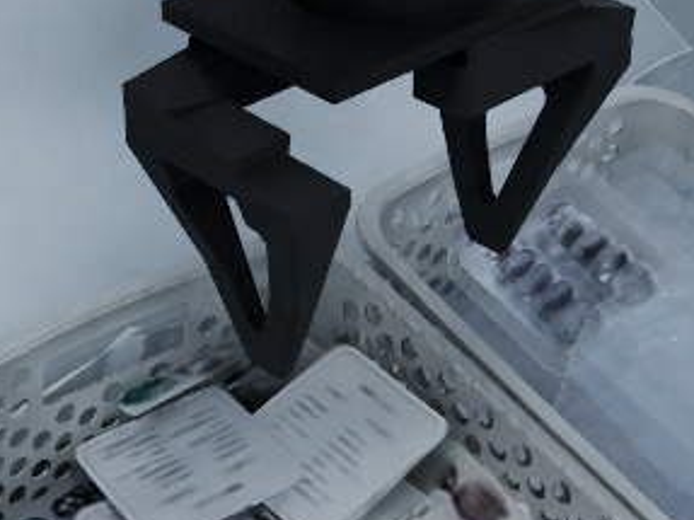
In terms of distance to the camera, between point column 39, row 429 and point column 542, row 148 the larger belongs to point column 39, row 429.
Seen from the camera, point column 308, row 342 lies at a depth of eight hundred twelve millimetres.
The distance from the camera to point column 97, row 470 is seven hundred sixty-five millimetres.
